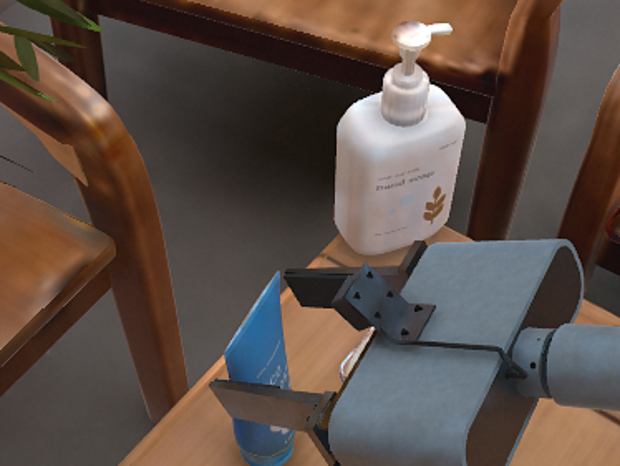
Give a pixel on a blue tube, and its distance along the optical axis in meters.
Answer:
(251, 345), 0.660 meters

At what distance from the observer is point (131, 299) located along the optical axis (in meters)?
1.204

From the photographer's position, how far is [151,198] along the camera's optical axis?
1.099 metres

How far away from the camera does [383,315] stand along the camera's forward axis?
0.596m

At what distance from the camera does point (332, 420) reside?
1.875ft

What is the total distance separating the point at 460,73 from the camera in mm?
1272

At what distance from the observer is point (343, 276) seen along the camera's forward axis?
67.6 cm

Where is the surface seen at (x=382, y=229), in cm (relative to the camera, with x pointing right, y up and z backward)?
(5.6, 0.2, -85.4)

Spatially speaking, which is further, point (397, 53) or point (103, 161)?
point (397, 53)

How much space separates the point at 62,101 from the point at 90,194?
4.47 inches

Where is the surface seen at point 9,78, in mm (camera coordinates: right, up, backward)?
(-171, 88, -622)

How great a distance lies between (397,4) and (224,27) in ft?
0.716

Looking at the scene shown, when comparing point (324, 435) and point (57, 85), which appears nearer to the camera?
point (324, 435)

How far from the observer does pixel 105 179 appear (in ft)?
3.468

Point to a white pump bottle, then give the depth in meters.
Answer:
[375, 179], 0.808 meters

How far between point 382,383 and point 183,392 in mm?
809

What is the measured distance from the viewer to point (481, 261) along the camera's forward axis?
0.613 meters

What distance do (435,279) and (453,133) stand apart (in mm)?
214
